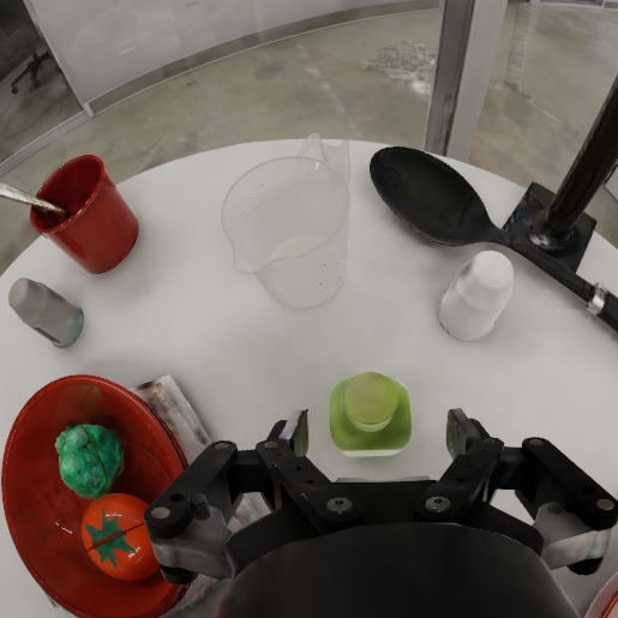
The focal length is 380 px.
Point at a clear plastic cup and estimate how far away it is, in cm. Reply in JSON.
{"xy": [293, 249], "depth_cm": 30.8}
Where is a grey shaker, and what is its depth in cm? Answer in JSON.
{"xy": [35, 311], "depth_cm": 21.8}
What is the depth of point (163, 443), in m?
0.168
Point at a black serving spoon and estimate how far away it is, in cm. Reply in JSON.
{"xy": [421, 207], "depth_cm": 32.3}
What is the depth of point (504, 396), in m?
0.248
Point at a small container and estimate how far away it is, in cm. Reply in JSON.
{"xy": [487, 273], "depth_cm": 21.6}
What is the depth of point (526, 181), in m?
1.322
